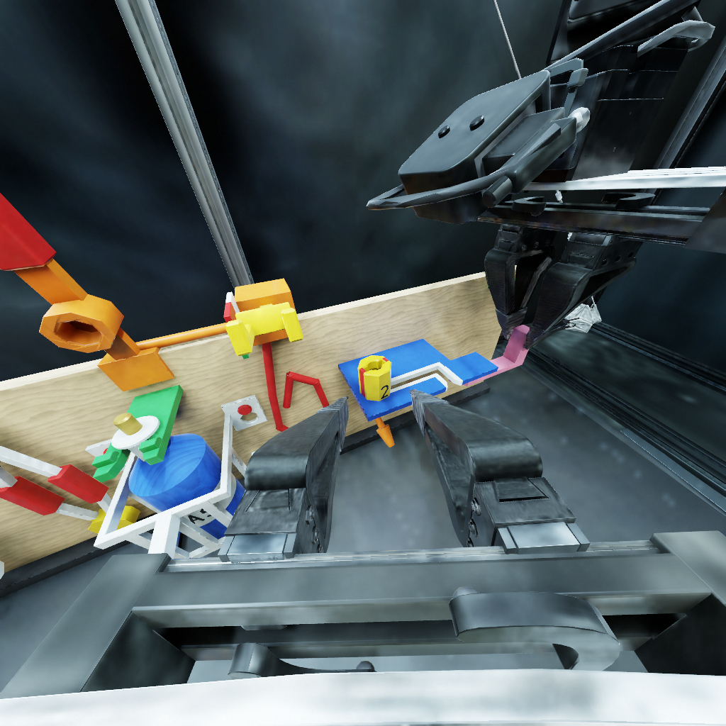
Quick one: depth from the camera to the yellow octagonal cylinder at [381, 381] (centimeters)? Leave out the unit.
16.6

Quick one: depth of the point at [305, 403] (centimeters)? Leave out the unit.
22.9

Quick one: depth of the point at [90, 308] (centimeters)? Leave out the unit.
11.7

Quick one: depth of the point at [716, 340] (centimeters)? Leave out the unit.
34.4

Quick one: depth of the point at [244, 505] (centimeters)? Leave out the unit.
6.7

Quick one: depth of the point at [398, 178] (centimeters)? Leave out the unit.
26.2

